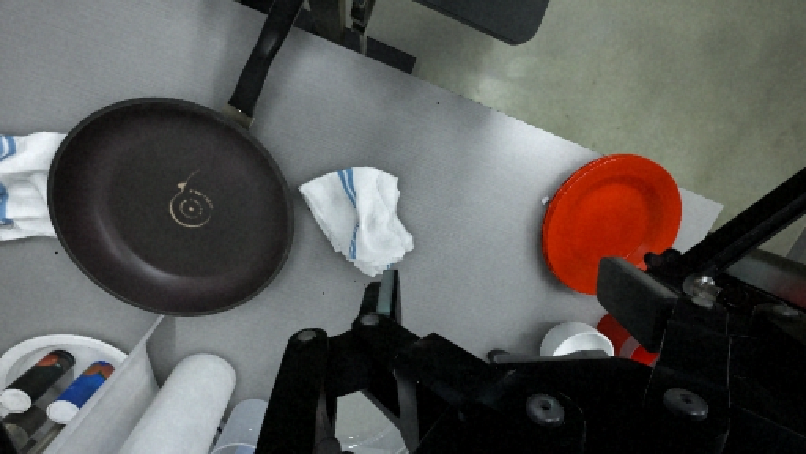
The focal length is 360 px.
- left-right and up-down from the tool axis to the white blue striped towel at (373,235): 3 inches left; 4 inches down
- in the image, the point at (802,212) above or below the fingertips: above
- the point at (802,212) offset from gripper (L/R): 11 inches right
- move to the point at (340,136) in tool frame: 5 inches left, 1 inch up, 16 inches forward
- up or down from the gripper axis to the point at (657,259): down
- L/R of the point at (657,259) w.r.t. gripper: right
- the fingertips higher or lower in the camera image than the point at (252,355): higher
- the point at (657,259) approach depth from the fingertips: 5 inches
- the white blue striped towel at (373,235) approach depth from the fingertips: 13 inches
